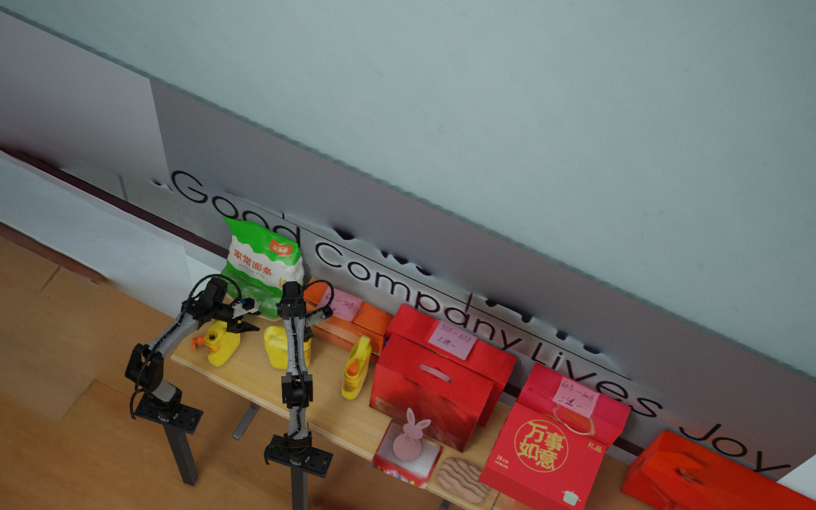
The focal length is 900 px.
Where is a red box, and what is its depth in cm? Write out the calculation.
Position in the image: (454, 402)
Edges: (375, 366), (478, 418)
Size in pixels = √((478 - 375)² + (418 - 366)²) = 115 px
True size ≈ 35.6 cm
Depth = focal length × true size / size in pixels = 900 × 35.6 / 115 = 278.6 cm
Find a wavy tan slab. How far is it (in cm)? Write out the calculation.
Position in the image: (450, 475)
Edges: (440, 467), (486, 493)
Size in pixels = √((486 - 440)² + (493 - 467)²) = 53 px
True size ≈ 17.1 cm
Depth = focal length × true size / size in pixels = 900 × 17.1 / 53 = 290.4 cm
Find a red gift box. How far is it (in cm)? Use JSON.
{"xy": [533, 393], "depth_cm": 277.6}
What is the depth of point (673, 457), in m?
2.710
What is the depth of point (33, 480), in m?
3.513
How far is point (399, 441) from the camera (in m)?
3.003
